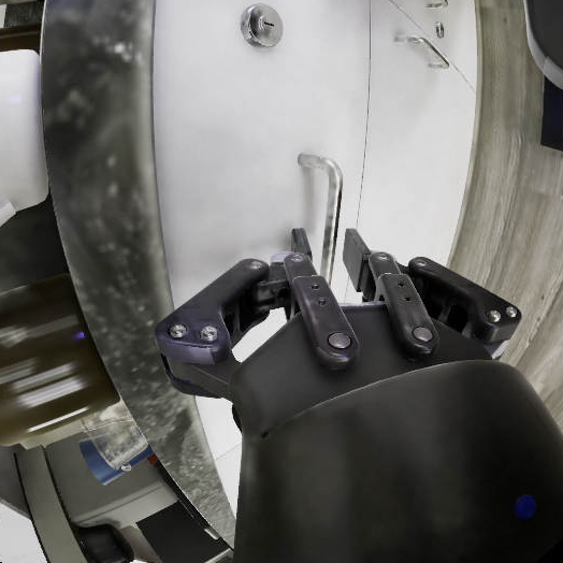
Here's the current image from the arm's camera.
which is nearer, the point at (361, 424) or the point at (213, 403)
point at (361, 424)
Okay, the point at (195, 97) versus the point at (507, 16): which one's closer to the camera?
point at (195, 97)
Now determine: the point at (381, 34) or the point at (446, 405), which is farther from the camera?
point at (381, 34)
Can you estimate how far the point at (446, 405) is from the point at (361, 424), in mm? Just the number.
13
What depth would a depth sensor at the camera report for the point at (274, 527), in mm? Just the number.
33
